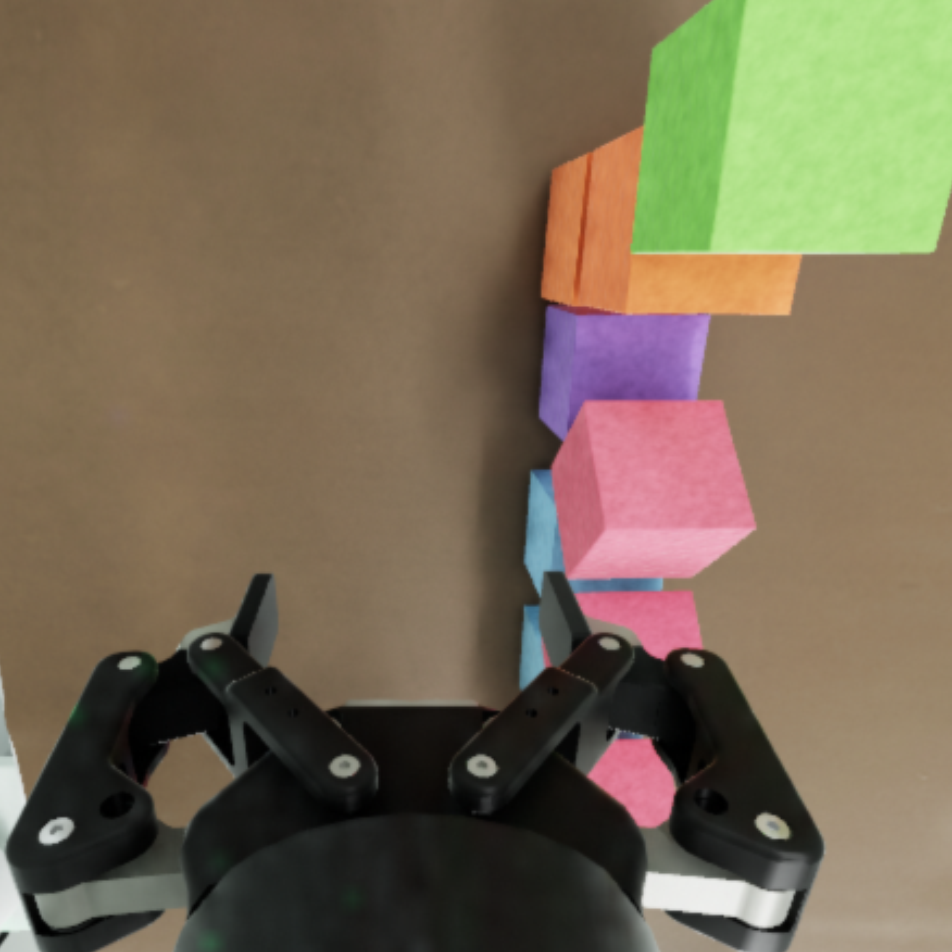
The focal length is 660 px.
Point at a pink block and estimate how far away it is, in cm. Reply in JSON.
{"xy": [685, 507], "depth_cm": 26.6}
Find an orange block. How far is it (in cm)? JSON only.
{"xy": [633, 277], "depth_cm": 23.6}
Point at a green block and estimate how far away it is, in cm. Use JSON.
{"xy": [850, 98], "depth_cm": 16.3}
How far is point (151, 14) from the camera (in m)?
0.305
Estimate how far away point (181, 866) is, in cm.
11.6
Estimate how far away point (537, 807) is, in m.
0.121
